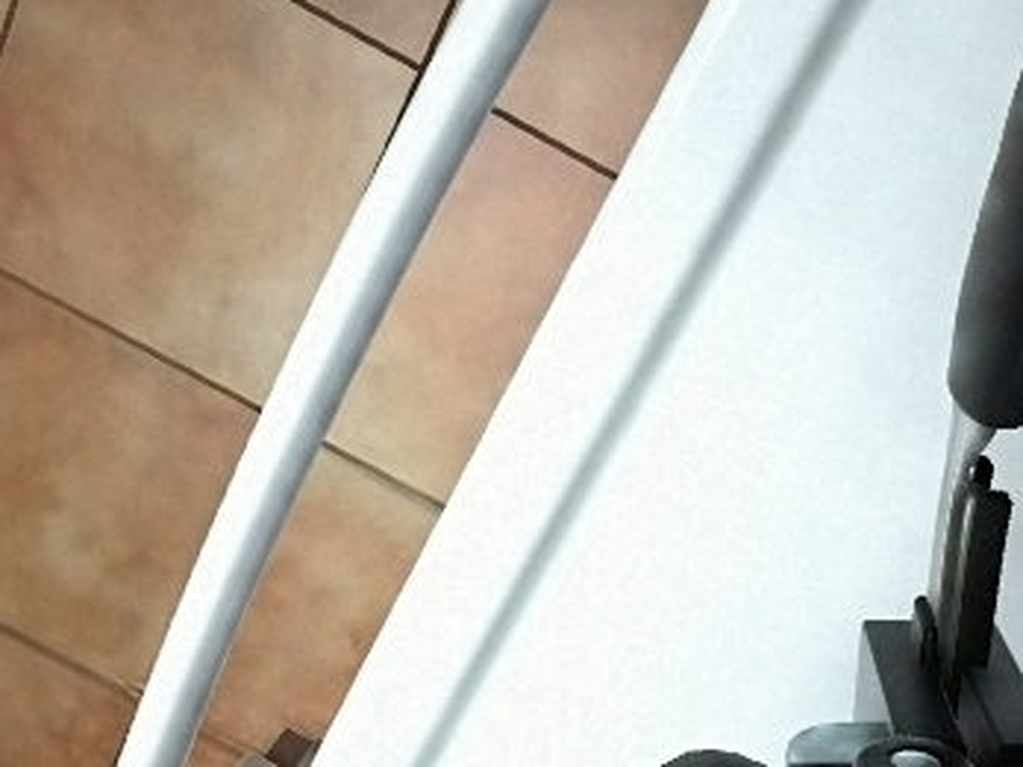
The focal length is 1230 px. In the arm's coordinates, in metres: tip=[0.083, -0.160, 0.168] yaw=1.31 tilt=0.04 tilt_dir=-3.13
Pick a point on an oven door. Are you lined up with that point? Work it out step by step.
Oven door: pixel (289, 451)
Where the gripper would land: (859, 513)
Error right in the picture ≈ -0.140 m
Error up in the picture ≈ -0.006 m (measured in the arm's xy plane; from this camera angle, the point appears above the landing spot)
Picture right, in the arm's axes = (cos(yaw), sin(yaw)) = (cos(1.31), sin(1.31)) = (0.258, 0.966)
Picture up, in the arm's axes = (-sin(yaw), cos(yaw)) = (-0.966, 0.258)
Move = error right × picture right + error up × picture up = -0.140 × (0.258, 0.966) + (-0.006) × (-0.966, 0.258) = (-0.030, -0.137) m
New position = tip + move = (0.083, -0.160) + (-0.030, -0.137) = (0.053, -0.297) m
Distance to move = √((-0.030)² + (-0.137)²) = 0.140 m
Lined up (within 0.02 m)? 0.140 ≥ 0.02, so no
